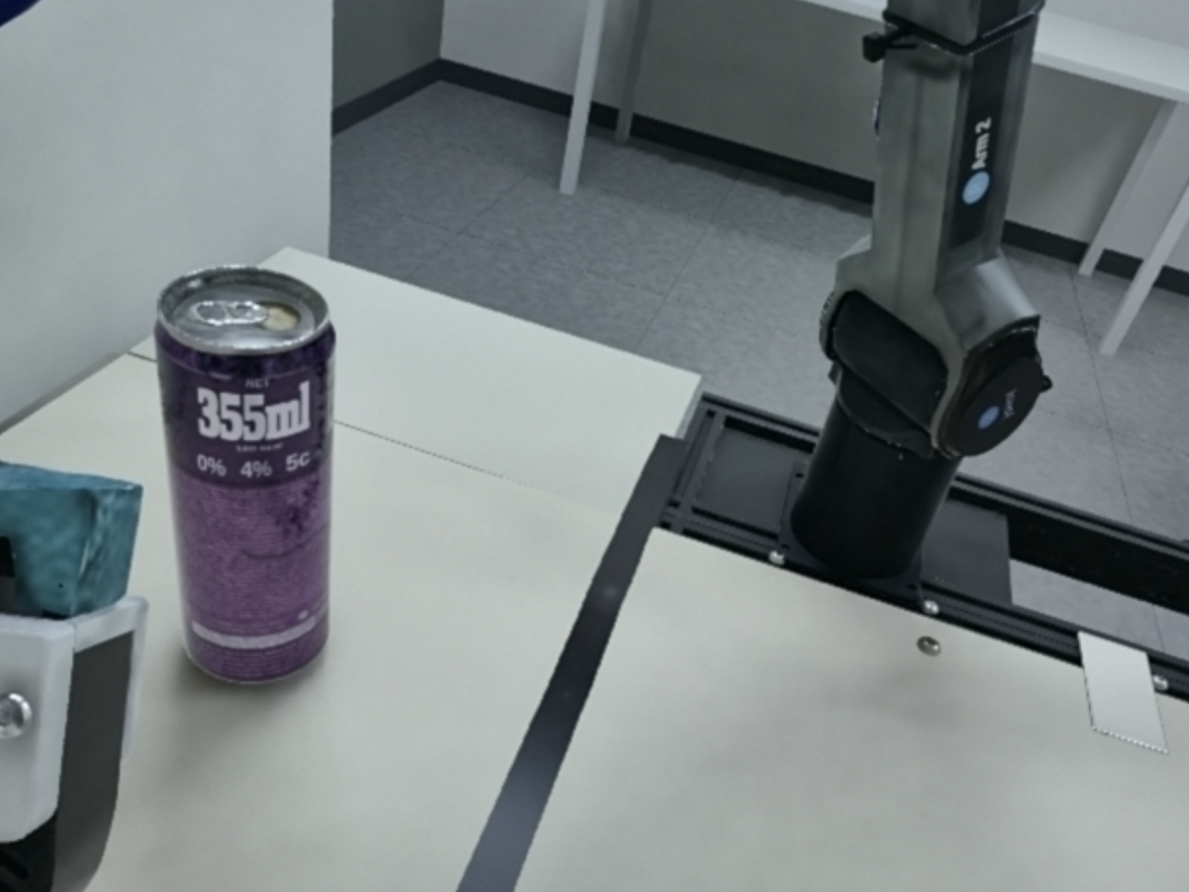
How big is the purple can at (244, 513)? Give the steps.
Real span ≈ 16.0 cm
Opposite edges: (244, 265), (244, 683)
Apparent span = 683 - 265 = 418 px
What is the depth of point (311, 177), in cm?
71.1
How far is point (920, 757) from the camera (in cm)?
43.9
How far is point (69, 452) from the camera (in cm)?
48.7
